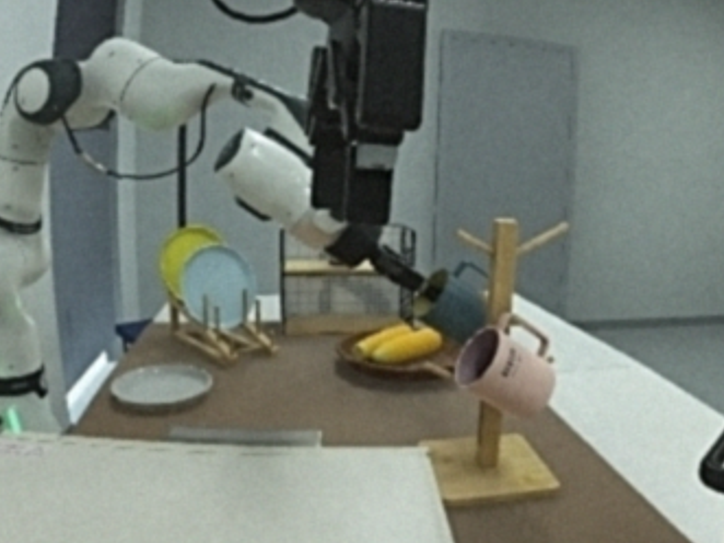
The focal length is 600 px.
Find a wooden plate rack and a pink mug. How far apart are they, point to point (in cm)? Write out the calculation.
Wooden plate rack: pixel (224, 355), depth ~ 114.4 cm
Pink mug: pixel (521, 371), depth ~ 67.1 cm
Offset across the image ~ 51.7 cm
Depth offset = 114.4 - 67.1 = 47.3 cm
Straight-line distance = sqrt(offset across the image**2 + depth offset**2) = sqrt(51.7**2 + 47.3**2) = 70.1 cm
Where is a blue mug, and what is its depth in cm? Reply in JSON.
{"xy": [456, 303], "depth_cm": 79.4}
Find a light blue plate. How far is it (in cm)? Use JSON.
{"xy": [235, 272], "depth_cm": 129.2}
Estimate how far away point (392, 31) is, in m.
0.243
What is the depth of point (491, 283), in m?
0.734
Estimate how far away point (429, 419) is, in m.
0.961
